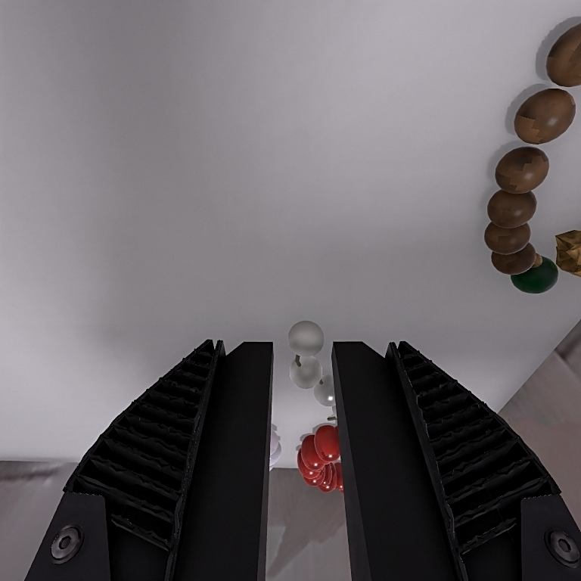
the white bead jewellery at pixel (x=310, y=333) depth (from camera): 9.6 cm
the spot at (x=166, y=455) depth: 7.1 cm
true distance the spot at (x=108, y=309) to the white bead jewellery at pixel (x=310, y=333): 6.0 cm
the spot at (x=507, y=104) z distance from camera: 6.6 cm
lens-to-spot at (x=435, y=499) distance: 6.3 cm
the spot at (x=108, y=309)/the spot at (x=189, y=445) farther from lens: The spot at (x=108, y=309)
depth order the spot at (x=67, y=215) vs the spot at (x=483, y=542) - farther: The spot at (x=67, y=215)
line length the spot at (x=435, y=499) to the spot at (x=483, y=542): 0.9 cm
